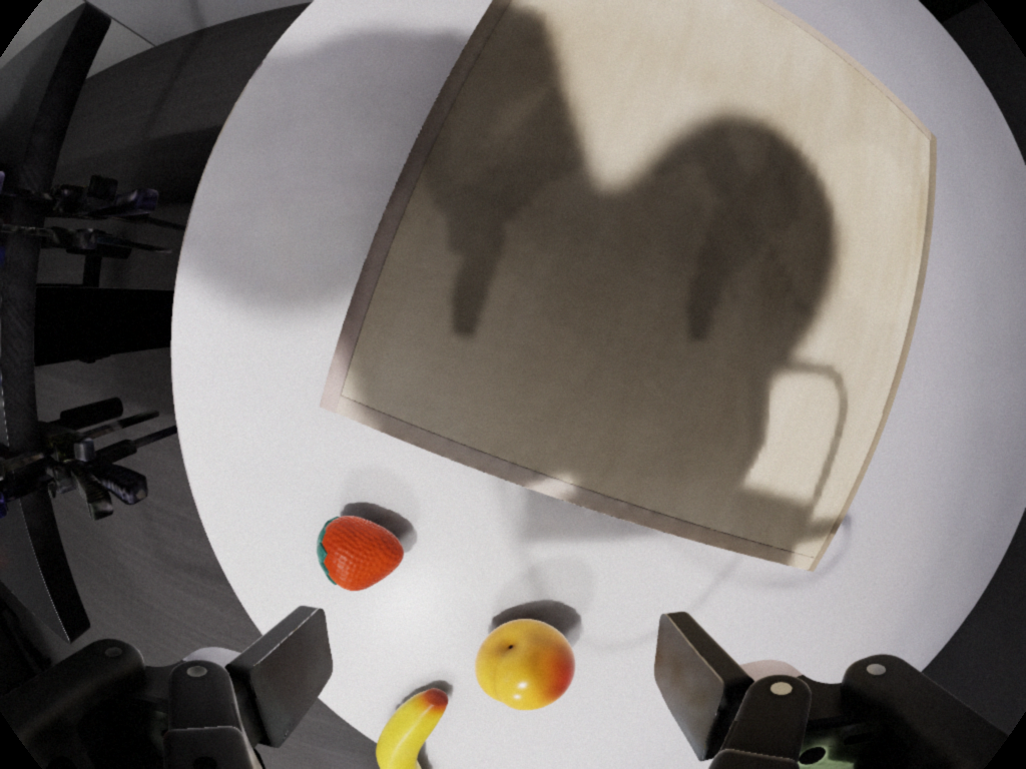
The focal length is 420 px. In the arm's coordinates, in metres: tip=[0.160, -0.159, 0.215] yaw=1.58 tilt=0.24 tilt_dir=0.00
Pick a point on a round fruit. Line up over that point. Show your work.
Round fruit: at (541, 665)
Spot straight below the gripper: (503, 473)
Offset right in the image ≈ 0.021 m
Offset up in the image ≈ -0.096 m
Image right, in the arm's axes = (cos(yaw), sin(yaw)) = (cos(1.58), sin(1.58)) = (-0.009, 1.000)
Image up, in the arm's axes = (-sin(yaw), cos(yaw)) = (-1.000, -0.009)
Move = offset right · image right + offset up · image up = 0.021 · (-0.009, 1.000) + (-0.096) · (-1.000, -0.009) = (0.096, 0.022) m
Target = tip + move = (0.160, -0.159) + (0.096, 0.022) = (0.256, -0.137) m
Distance to move = √(0.096² + 0.022²) = 0.098 m
Already lined up (within 0.02 m)? 0.098 ≥ 0.02, so no
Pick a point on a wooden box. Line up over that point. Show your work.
Wooden box: at (710, 256)
Spot straight below the gripper: (503, 473)
Offset right in the image ≈ 0.089 m
Offset up in the image ≈ 0.113 m
Image right, in the arm's axes = (cos(yaw), sin(yaw)) = (cos(1.58), sin(1.58)) = (-0.009, 1.000)
Image up, in the arm's axes = (-sin(yaw), cos(yaw)) = (-1.000, -0.009)
Move = offset right · image right + offset up · image up = 0.089 · (-0.009, 1.000) + 0.113 · (-1.000, -0.009) = (-0.114, 0.088) m
Target = tip + move = (0.160, -0.159) + (-0.114, 0.088) = (0.046, -0.071) m
Distance to move = √((-0.114)² + 0.088²) = 0.144 m
Already lined up (within 0.02 m)? 0.144 ≥ 0.02, so no
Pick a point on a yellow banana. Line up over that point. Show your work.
Yellow banana: at (427, 712)
Spot straight below the gripper: (503, 473)
Offset right in the image ≈ -0.057 m
Offset up in the image ≈ -0.184 m
Image right, in the arm's axes = (cos(yaw), sin(yaw)) = (cos(1.58), sin(1.58)) = (-0.009, 1.000)
Image up, in the arm's axes = (-sin(yaw), cos(yaw)) = (-1.000, -0.009)
Move = offset right · image right + offset up · image up = -0.057 · (-0.009, 1.000) + (-0.184) · (-1.000, -0.009) = (0.185, -0.055) m
Target = tip + move = (0.160, -0.159) + (0.185, -0.055) = (0.345, -0.214) m
Distance to move = √(0.185² + (-0.055)²) = 0.193 m
Already lined up (within 0.02 m)? 0.193 ≥ 0.02, so no
